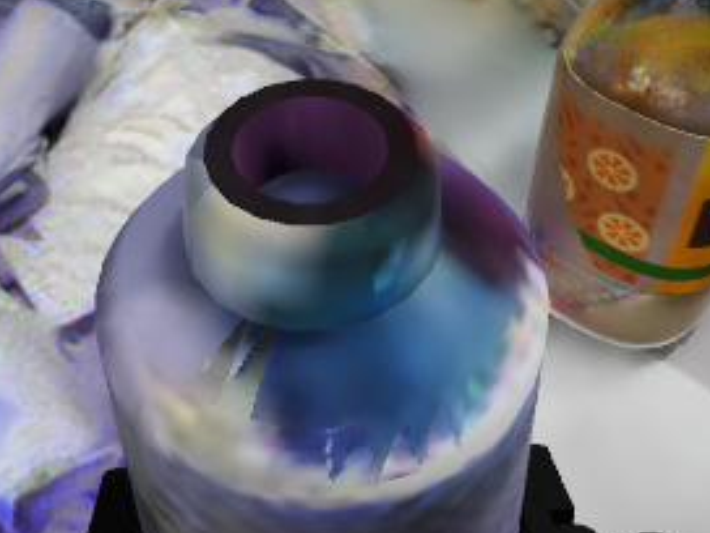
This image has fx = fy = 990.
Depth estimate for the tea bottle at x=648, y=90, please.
Maybe 36.6 centimeters.
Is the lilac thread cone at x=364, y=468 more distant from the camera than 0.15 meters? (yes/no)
no
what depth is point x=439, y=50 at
Close to 68.8 centimeters.
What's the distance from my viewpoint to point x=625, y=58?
The camera is 37.0 centimeters from point x=625, y=58.
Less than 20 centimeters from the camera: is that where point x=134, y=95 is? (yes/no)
no
